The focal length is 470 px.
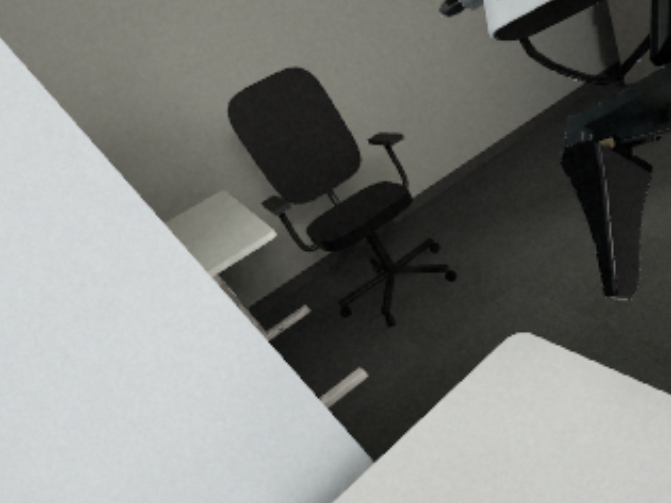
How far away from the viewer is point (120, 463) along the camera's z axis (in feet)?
1.92

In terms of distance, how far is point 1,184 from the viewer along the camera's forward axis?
559 millimetres

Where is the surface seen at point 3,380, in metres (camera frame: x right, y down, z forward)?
(-0.288, 0.124, 0.538)

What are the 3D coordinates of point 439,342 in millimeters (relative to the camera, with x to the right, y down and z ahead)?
(448, 378, 1898)

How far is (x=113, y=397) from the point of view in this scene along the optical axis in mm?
591

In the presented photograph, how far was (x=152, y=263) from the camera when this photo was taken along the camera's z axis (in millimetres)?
634

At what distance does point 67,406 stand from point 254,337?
8.33 inches

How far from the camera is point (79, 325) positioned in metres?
0.58

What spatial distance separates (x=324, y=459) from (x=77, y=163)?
1.649 feet

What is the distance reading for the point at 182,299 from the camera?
0.65m

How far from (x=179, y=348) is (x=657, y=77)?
0.59 m

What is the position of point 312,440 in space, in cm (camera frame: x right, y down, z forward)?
(-2.3, 28.8, 74.1)

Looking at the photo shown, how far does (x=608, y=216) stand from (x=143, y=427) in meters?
0.57

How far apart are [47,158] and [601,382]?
2.017 ft

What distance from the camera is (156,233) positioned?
0.64 metres

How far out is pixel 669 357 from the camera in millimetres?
1196

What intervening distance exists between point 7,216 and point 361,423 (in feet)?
4.71

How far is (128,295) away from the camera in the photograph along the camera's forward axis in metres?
0.61
